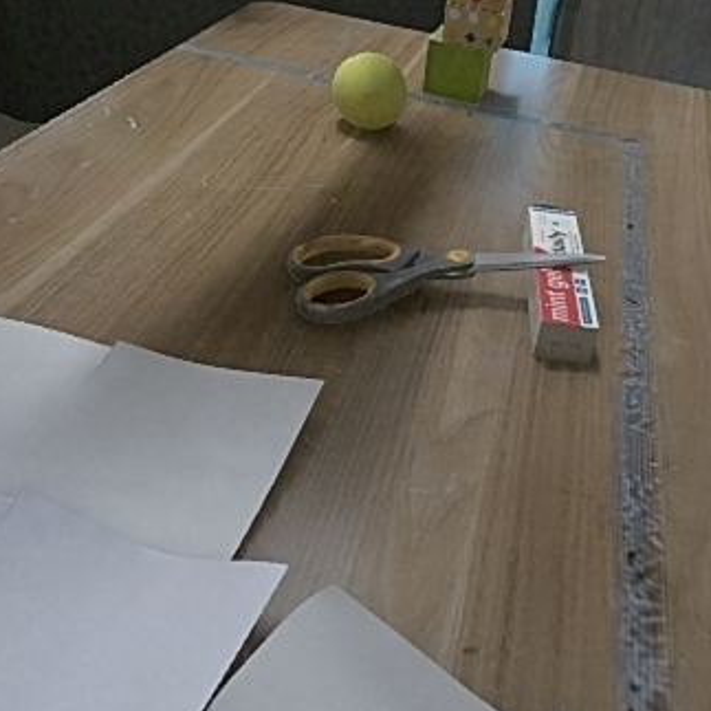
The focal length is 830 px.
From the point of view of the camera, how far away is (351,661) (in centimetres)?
29.4

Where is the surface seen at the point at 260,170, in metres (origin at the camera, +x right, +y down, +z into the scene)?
(-0.071, -0.143, 0.655)

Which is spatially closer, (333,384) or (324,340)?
(333,384)

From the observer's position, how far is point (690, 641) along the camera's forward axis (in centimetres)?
33.5

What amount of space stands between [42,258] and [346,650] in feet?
1.125

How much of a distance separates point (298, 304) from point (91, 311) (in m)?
0.114

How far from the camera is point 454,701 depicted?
11.06 inches

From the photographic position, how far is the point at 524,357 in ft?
1.592

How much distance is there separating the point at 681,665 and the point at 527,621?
0.065 m

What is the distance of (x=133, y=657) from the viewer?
1.029ft

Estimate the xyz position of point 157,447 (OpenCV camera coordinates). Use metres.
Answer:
(-0.090, 0.043, 0.406)

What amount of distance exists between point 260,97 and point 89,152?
0.183 meters

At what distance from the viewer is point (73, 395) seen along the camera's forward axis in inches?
17.09

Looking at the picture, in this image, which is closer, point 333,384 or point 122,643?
point 122,643

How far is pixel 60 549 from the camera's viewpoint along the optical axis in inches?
13.92

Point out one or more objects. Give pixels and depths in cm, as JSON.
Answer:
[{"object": "green cube", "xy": [472, 73], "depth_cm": 79.5}, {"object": "scissors", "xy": [401, 263], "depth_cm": 52.1}, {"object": "yellow-green ball", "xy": [357, 82], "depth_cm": 69.4}, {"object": "beige patterned cube", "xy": [472, 14], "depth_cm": 76.3}]

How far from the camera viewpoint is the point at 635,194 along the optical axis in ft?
2.223

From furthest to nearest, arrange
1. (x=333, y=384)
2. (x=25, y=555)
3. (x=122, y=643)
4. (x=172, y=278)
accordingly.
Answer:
(x=172, y=278)
(x=333, y=384)
(x=25, y=555)
(x=122, y=643)
